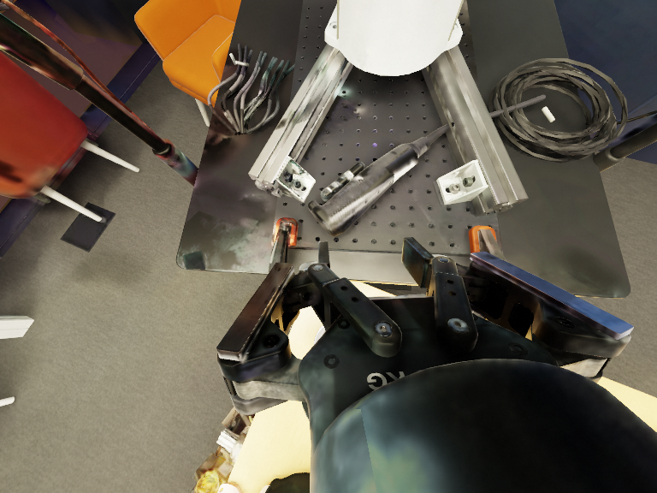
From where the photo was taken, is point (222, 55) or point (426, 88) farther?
point (222, 55)

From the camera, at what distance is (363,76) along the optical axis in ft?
1.208

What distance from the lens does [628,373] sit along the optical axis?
1.020 meters

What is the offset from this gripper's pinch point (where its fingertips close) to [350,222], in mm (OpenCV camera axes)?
(-1, -32, 101)

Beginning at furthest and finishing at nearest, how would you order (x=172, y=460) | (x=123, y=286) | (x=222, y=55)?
(x=123, y=286)
(x=172, y=460)
(x=222, y=55)

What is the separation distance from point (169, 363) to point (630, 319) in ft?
7.609

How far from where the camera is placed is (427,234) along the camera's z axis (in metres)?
0.293

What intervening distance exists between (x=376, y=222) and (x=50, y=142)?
5.196 ft

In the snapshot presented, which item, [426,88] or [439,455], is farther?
[426,88]

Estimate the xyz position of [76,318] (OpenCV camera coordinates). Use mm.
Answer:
(-1389, 399, 1207)

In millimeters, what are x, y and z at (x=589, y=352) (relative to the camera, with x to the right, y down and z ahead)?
(89, 36, 74)

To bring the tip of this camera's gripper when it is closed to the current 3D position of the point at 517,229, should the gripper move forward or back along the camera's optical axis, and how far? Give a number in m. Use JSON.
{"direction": "forward", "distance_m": 0.128}

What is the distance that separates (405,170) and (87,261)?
6.033 ft

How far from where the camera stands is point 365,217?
11.96 inches

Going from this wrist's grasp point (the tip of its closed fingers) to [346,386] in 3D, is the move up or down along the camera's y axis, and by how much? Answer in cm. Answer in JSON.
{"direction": "down", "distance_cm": 3.9}

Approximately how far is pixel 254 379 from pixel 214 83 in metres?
1.350

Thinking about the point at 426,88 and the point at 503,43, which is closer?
the point at 426,88

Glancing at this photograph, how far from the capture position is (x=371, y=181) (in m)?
0.277

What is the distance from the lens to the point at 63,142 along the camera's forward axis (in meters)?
1.052

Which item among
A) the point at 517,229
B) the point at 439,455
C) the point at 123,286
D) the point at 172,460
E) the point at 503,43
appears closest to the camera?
the point at 439,455

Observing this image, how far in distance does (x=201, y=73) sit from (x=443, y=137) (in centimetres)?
125.2

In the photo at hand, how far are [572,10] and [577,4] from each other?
1.8cm

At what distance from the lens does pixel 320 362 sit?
0.236 ft

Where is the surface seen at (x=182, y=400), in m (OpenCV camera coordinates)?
(-0.716, 0.758, 1.075)

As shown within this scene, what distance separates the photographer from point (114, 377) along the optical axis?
111.7cm

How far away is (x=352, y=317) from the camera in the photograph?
82 millimetres

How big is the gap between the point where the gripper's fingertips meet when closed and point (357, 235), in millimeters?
125
